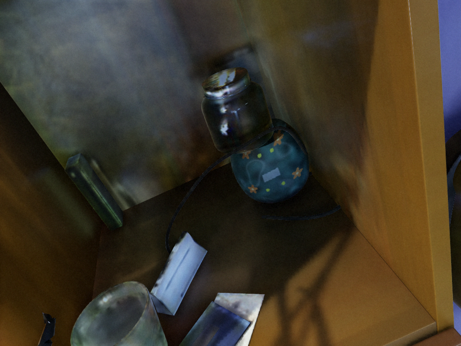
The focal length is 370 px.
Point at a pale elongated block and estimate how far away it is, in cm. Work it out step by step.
Location: (167, 292)
Opposite edges: (158, 312), (195, 240)
Apparent size = sqrt((195 - 158)^2 + (312 - 240)^2) = 81 px
Real size ≈ 9.3 cm
Depth = focal length * real size / apparent size = 370 * 9.3 / 81 = 42.5 cm
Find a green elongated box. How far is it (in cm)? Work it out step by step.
Location: (86, 183)
Opposite edges: (69, 157), (119, 226)
Apparent size = sqrt((119 - 69)^2 + (226 - 157)^2) = 85 px
Real size ≈ 13.0 cm
Depth = focal length * real size / apparent size = 370 * 13.0 / 85 = 56.6 cm
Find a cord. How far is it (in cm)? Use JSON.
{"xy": [205, 173], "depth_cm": 43.2}
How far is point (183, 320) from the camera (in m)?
0.400
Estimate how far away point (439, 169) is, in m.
0.223
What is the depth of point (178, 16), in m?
0.501
